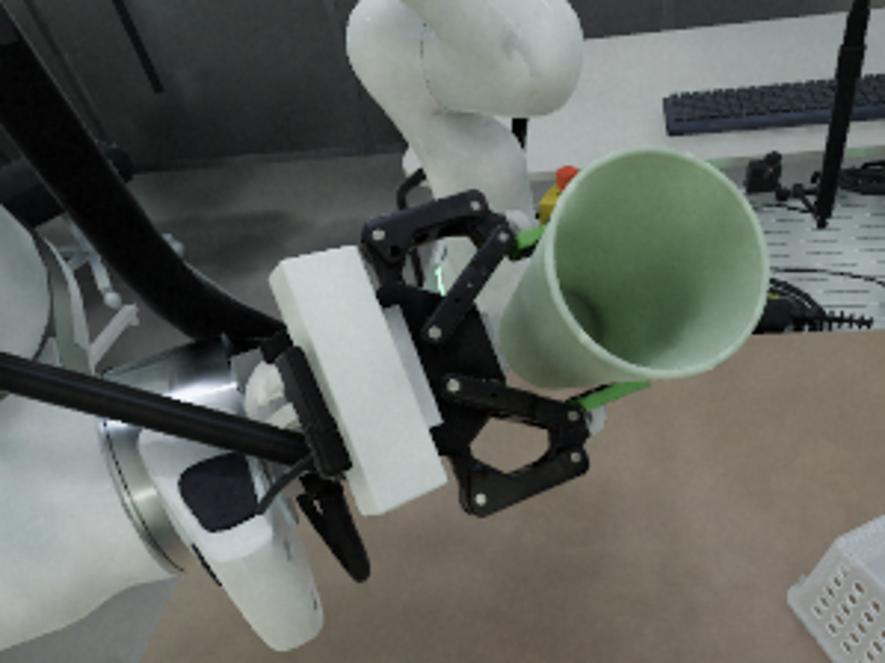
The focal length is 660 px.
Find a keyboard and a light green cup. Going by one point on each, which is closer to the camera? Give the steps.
Keyboard: at (785, 102), depth ≈ 109.7 cm
Light green cup: at (649, 270), depth ≈ 32.9 cm
Comparison: 32.9 < 109.7
Closer to the camera: light green cup
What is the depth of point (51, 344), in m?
0.247
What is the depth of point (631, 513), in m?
0.495
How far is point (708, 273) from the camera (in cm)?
28.6
